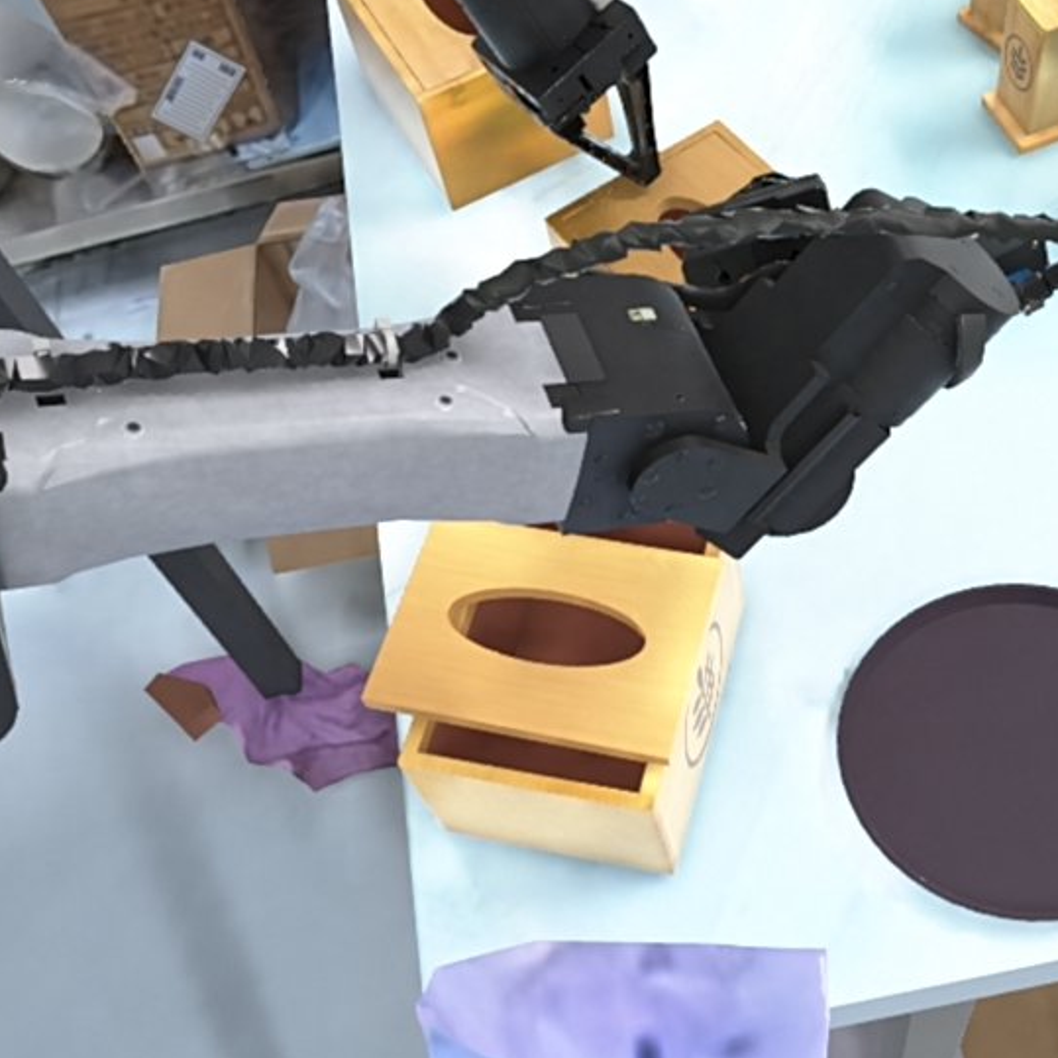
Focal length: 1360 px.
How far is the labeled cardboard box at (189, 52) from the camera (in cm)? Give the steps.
Actual size ≈ 21.3 cm
Edge pixels: (94, 90), (247, 31)
Size in the image = √((247 - 94)² + (90 - 31)²) = 164 px
Depth = focal length · actual size / size in the image = 1360 · 21.3 / 164 = 176.6 cm
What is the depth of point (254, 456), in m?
0.40
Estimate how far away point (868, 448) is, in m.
0.50
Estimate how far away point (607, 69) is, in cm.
65.5
